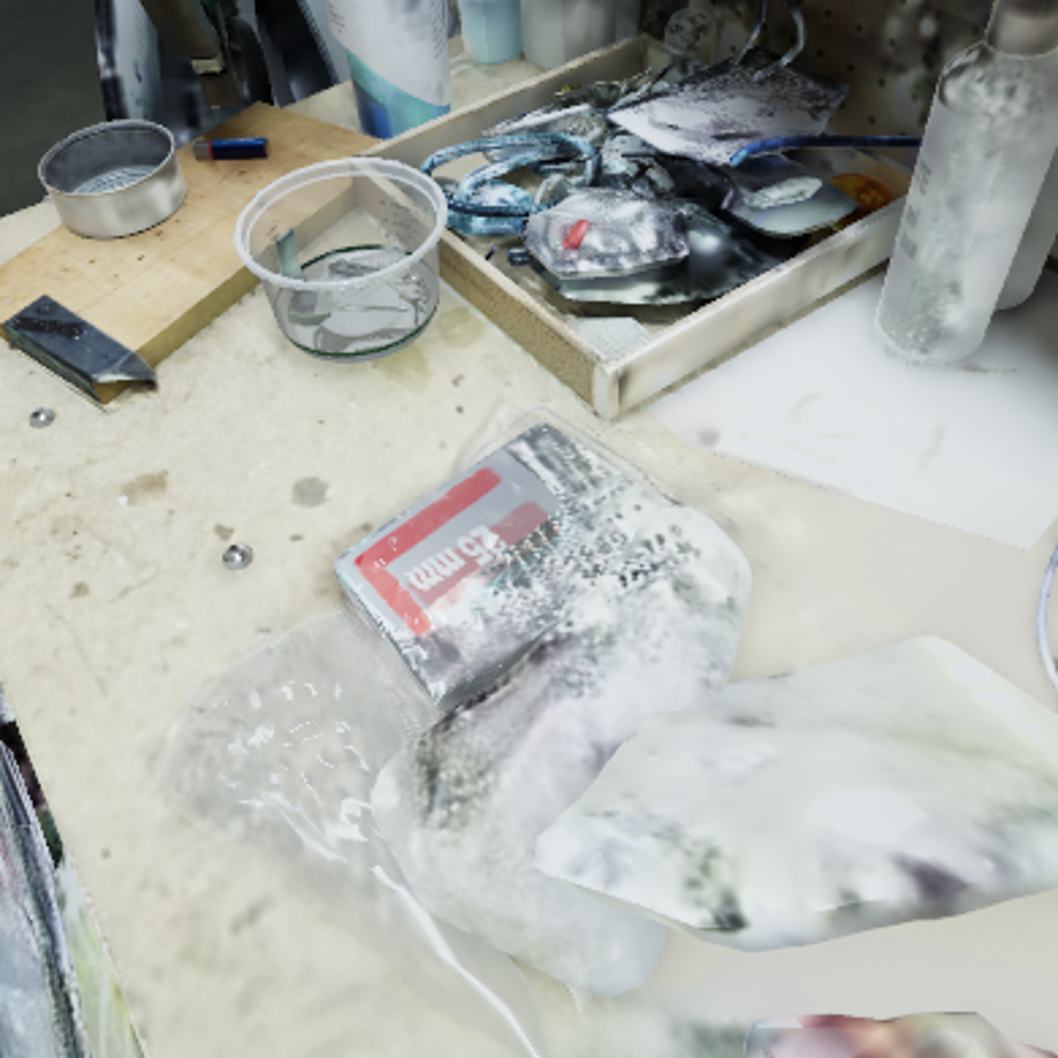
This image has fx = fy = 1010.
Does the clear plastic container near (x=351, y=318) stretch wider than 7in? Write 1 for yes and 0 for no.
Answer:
0
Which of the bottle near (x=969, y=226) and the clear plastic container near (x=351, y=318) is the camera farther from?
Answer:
clear plastic container
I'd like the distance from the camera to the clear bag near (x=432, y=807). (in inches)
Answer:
14.8
